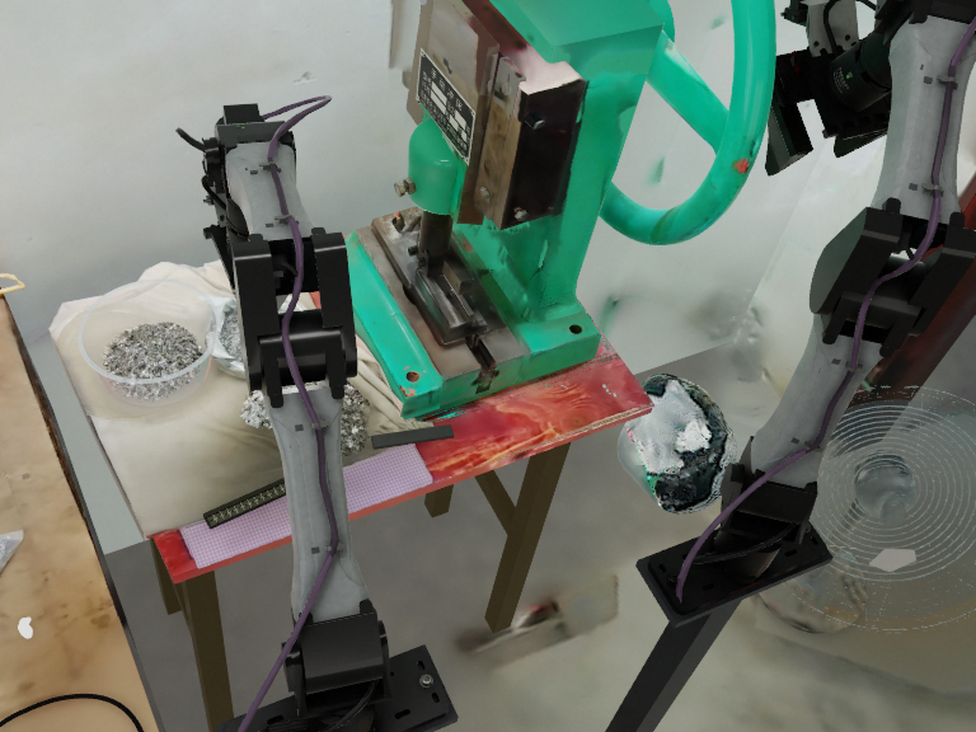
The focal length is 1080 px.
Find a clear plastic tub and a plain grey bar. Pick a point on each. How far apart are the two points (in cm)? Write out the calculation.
Clear plastic tub: pixel (92, 332), depth ~ 121.1 cm
Plain grey bar: pixel (430, 436), depth ~ 122.8 cm
Difference across the image ~ 39.5 cm
Depth difference = 122.8 - 121.1 = 1.7 cm
Straight-line distance = sqrt(difference across the image**2 + depth difference**2) = sqrt(39.5**2 + 1.7**2) = 39.5 cm
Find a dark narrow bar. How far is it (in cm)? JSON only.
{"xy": [266, 496], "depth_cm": 114.9}
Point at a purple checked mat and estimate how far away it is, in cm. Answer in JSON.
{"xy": [201, 540], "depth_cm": 111.1}
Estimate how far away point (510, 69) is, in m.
0.97
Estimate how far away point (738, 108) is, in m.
1.00
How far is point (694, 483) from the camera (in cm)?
168.5
